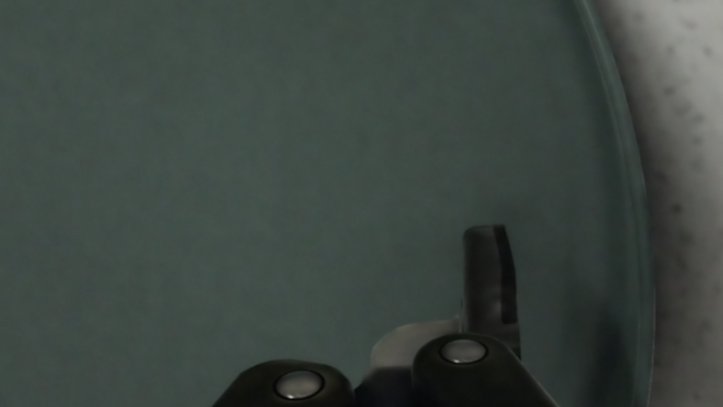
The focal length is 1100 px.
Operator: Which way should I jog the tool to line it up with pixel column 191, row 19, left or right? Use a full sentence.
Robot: Compared with the jaws, pixel column 191, row 19 is off to the left.
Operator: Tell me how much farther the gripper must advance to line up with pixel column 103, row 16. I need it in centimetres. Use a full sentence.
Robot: The along-axis distance from the fingertips to pixel column 103, row 16 works out to 6.4 centimetres.
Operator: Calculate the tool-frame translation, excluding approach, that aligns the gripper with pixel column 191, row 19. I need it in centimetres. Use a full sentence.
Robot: To line the gripper up with pixel column 191, row 19 in its own frame, it should move 8.5 centimetres to the left and 2.7 centimetres up.
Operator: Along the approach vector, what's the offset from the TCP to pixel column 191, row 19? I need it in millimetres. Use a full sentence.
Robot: The fingertips would draw level with pixel column 191, row 19 after a forward move of 55 millimetres.
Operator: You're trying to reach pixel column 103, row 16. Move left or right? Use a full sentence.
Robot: Relative to the gripper, pixel column 103, row 16 is on the left.
